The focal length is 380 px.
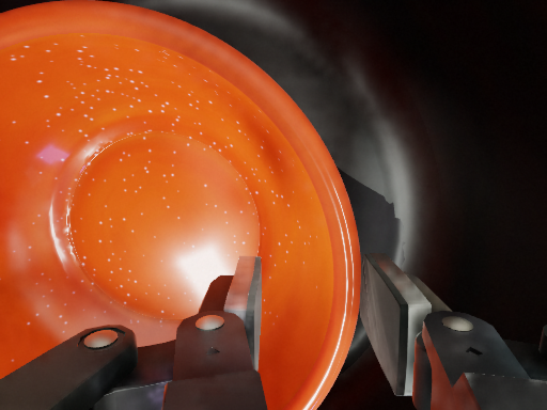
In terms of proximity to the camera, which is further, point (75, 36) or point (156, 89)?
point (156, 89)

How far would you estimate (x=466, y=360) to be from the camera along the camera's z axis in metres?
0.060

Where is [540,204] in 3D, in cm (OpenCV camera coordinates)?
(7.5, 0.0, 10.7)

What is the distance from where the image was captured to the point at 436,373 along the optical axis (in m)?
0.062

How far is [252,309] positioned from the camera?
79mm

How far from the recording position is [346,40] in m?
0.151

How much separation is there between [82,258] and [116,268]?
1.7 cm

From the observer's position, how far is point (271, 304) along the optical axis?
166 mm

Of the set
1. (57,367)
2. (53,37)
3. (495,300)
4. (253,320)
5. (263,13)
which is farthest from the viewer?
(263,13)

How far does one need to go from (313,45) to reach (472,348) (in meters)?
0.130

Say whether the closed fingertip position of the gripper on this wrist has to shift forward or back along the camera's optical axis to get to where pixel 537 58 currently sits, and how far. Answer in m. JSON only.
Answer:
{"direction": "back", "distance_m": 0.033}

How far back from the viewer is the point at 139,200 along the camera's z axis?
0.560 ft

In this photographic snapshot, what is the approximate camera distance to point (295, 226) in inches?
6.08

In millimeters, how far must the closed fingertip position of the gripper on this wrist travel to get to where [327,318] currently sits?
16

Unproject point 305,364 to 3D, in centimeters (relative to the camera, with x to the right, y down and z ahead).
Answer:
(1.1, 5.5, 13.1)

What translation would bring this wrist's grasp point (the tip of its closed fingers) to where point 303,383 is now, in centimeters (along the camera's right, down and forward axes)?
(-0.1, 3.5, 0.9)

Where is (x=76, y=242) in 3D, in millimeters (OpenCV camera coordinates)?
(-92, 18, 178)

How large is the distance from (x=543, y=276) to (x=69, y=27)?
0.496 ft

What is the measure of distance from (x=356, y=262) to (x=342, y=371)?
0.098 m

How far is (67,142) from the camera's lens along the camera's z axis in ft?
0.529

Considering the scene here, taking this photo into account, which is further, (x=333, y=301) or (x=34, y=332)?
(x=34, y=332)

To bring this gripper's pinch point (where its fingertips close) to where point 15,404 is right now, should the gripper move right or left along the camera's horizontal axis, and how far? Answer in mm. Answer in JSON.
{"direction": "left", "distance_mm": 46}

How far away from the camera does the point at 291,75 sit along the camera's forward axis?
161 millimetres

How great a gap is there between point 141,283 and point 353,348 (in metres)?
0.106

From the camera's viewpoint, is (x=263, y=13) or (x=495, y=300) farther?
(x=263, y=13)

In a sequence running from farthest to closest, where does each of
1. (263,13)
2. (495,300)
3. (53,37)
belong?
(263,13), (495,300), (53,37)

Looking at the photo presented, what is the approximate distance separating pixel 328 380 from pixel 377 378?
0.068 metres
